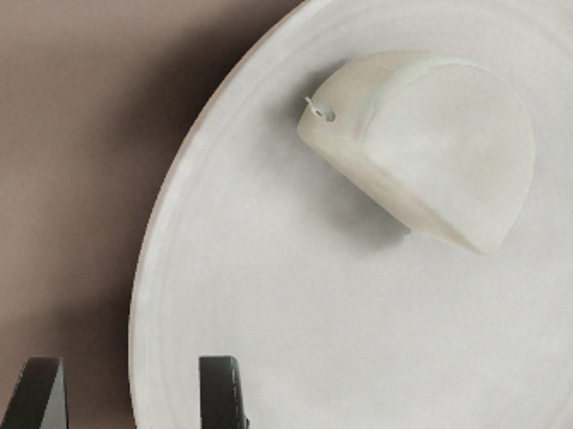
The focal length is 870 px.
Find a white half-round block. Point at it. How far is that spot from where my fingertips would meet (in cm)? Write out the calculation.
Where the fingertips would meet: pixel (142, 411), depth ≈ 16.8 cm
White half-round block: pixel (450, 176), depth ≈ 21.8 cm
Forward = object depth − fingertip depth = 21.8 − 16.8 = 5.0 cm
Right of the fingertips ≈ 7.5 cm
Down from the fingertips ≈ -5.0 cm
Straight-line distance = √(forward² + right² + down²) = √(5.0² + 7.5² + (-5.0)²) = 10.3 cm
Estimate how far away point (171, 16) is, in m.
0.22
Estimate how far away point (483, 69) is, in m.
0.22
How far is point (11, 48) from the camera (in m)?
0.20
